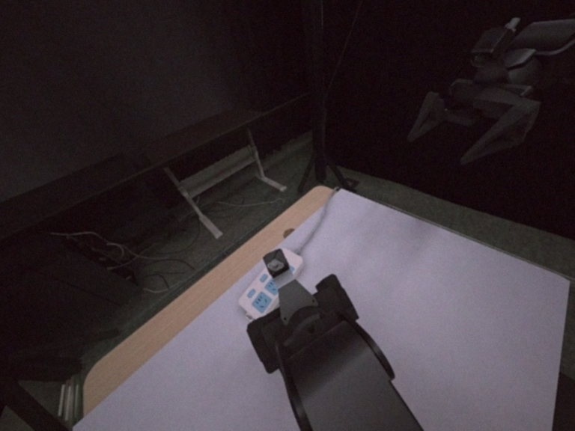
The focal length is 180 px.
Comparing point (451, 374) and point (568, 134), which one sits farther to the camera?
point (568, 134)

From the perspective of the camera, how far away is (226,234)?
147.3 cm

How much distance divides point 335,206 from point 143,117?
1.541 metres

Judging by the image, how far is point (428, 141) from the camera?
1134 millimetres

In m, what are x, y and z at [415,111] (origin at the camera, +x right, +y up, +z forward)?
(0.769, 0.625, 1.083)

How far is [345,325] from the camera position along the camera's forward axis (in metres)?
0.150

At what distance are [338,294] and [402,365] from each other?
184 millimetres

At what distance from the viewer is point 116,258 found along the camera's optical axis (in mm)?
1505

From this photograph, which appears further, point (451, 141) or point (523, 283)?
point (451, 141)

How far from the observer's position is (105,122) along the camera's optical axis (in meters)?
1.197

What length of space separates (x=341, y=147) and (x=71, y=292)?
208.2cm

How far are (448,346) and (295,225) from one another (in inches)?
16.25

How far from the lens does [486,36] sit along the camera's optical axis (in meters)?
0.224

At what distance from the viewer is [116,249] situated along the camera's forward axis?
158.2cm

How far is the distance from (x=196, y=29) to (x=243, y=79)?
43.8cm

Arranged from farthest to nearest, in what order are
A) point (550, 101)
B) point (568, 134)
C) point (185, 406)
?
1. point (568, 134)
2. point (550, 101)
3. point (185, 406)

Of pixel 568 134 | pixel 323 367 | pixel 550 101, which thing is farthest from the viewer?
pixel 568 134

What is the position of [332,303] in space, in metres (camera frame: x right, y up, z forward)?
(0.058, -0.112, 0.229)

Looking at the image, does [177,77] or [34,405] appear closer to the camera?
[34,405]

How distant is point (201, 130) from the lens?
1294 millimetres

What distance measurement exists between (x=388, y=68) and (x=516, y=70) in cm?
104.6

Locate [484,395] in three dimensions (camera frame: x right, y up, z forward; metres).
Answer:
(0.286, -0.261, 0.260)

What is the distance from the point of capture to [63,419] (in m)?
0.805
